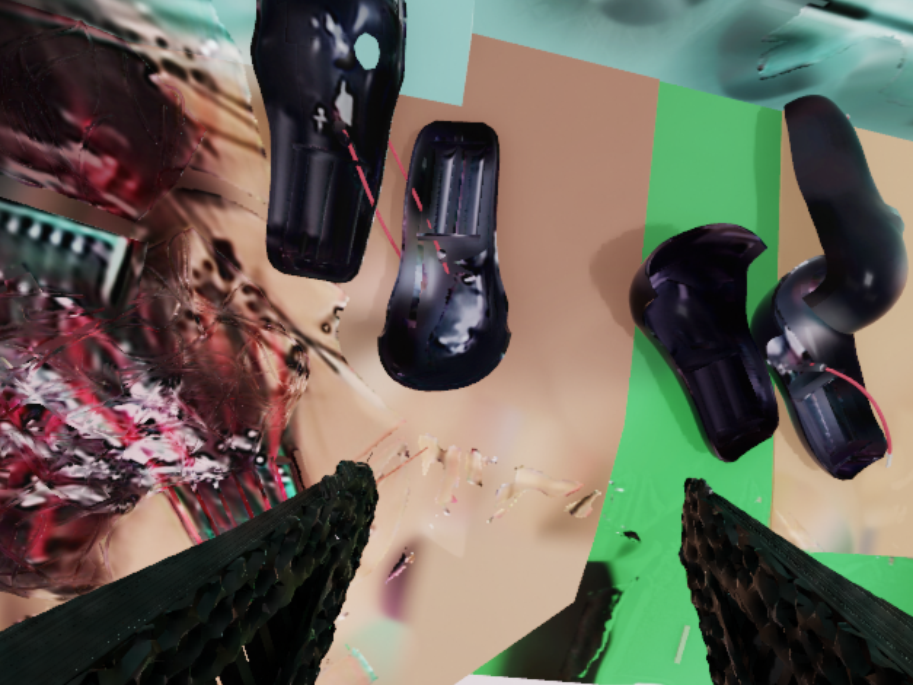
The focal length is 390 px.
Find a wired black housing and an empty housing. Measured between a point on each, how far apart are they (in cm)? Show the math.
Wired black housing: at (788, 341), depth ≈ 25.8 cm
Empty housing: at (705, 286), depth ≈ 24.2 cm
Gap in the image plane ≈ 7.1 cm
Depth gap = 25.8 - 24.2 = 1.6 cm
Distance = √(gap in the image plane² + depth gap²) = √(7.1² + 1.6²) = 7.3 cm
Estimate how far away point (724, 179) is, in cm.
25.8
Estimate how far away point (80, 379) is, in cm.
16.9
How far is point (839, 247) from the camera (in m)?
0.21
